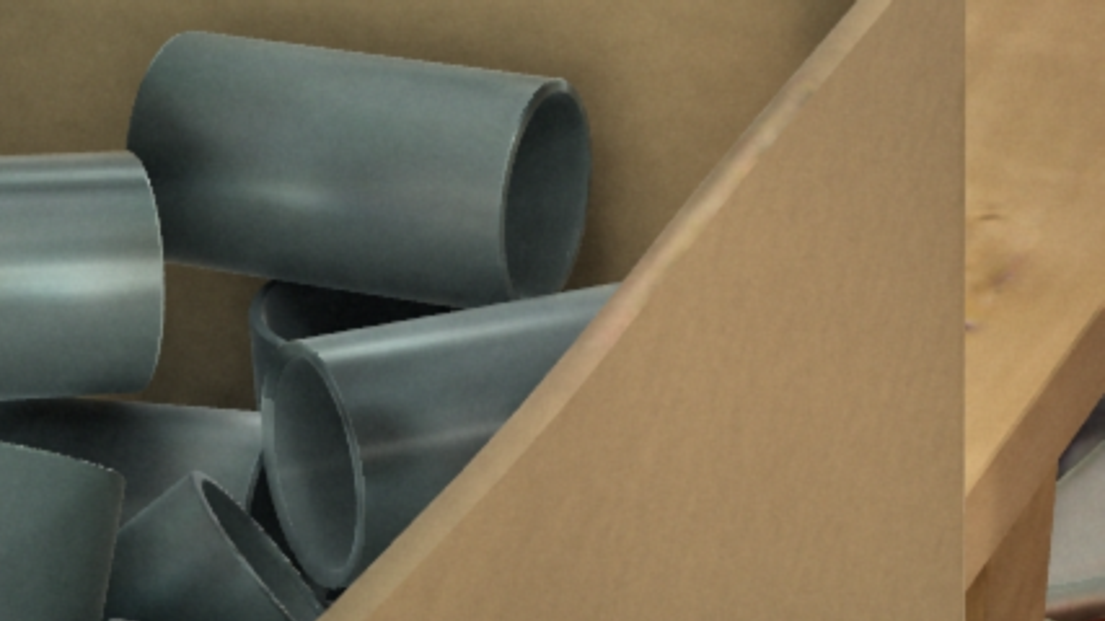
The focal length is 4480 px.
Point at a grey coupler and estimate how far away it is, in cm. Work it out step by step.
Position in the image: (314, 208)
Edge pixels: (127, 142), (589, 203)
Size in the image = sqrt((589 - 127)^2 + (203 - 142)^2) = 466 px
Real size ≈ 5.5 cm
Distance = focal length * real size / size in the image = 4480 * 5.5 / 466 = 52.9 cm
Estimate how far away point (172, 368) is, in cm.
57.2
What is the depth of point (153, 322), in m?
0.505
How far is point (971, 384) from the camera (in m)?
0.669
